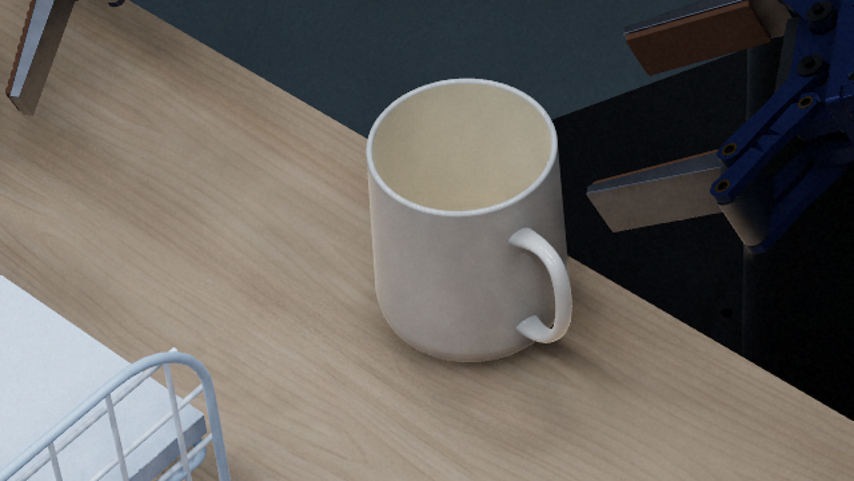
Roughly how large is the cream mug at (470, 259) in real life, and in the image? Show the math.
Real span ~ 11.8 cm
Opposite edges: (454, 79), (479, 361)
Apparent span = sqrt((479 - 454)**2 + (361 - 79)**2) = 283 px
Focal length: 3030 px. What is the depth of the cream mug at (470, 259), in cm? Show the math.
Distance = focal length * real span / apparent span = 3030 * 11.8 / 283 = 126.3 cm
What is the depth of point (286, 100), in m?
1.383
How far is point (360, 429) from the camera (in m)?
1.249
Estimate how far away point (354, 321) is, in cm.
128.9
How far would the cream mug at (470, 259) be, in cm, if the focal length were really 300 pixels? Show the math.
Distance = focal length * real span / apparent span = 300 * 11.8 / 283 = 12.5 cm
